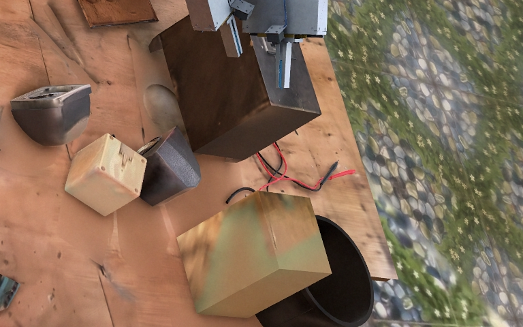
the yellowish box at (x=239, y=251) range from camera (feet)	9.9
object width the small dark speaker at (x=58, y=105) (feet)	0.4
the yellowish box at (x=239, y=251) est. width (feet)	0.8
